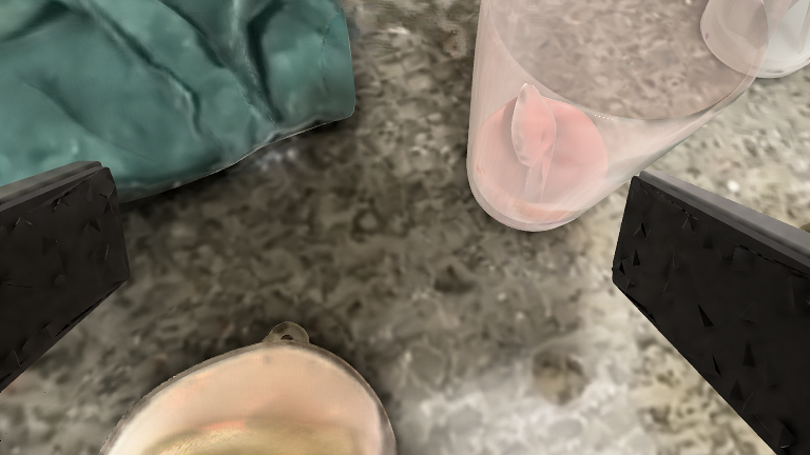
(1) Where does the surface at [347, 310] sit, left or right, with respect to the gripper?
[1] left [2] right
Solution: 1
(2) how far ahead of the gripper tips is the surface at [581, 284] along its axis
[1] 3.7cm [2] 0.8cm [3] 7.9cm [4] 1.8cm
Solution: 3
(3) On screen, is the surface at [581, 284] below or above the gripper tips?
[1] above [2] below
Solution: 2
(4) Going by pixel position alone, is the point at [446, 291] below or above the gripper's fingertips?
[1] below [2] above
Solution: 1
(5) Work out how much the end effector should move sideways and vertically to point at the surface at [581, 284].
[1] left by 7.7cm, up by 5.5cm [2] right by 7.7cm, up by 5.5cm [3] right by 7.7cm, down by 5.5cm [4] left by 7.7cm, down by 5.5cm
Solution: 3
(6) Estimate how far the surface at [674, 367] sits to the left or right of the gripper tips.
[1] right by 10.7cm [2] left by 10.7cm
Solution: 1
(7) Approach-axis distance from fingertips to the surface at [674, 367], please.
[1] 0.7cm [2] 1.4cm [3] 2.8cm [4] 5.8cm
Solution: 4
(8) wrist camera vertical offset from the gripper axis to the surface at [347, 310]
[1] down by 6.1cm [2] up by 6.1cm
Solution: 1
